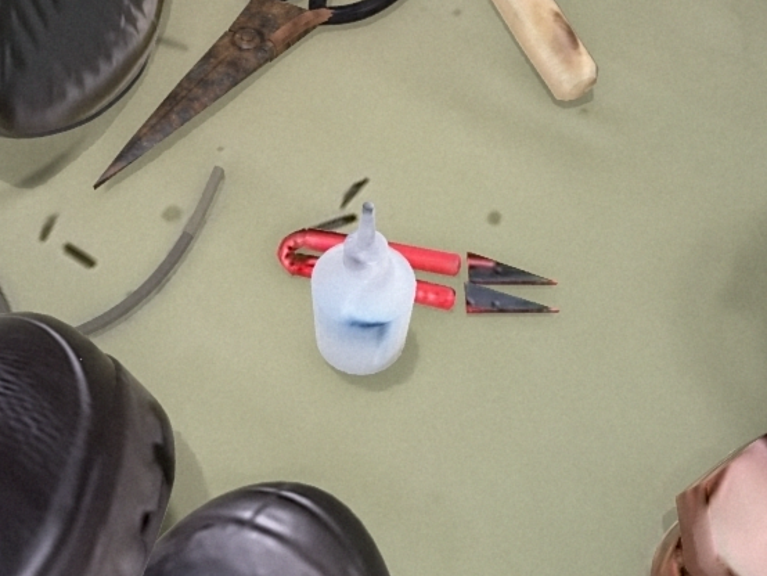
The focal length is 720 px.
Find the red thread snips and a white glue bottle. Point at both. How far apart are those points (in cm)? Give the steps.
Red thread snips: at (482, 303), depth: about 29.1 cm
White glue bottle: at (356, 324), depth: about 23.4 cm
Offset in the image plane: about 5.0 cm
Depth offset = 29.1 - 23.4 = 5.7 cm
Total distance = sqrt(offset in the image plane^2 + depth offset^2) = sqrt(5.0^2 + 5.7^2) = 7.6 cm
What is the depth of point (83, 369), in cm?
20.6
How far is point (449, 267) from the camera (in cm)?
29.5
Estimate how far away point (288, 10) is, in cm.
34.9
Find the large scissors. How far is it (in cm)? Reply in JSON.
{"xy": [240, 46], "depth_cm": 33.6}
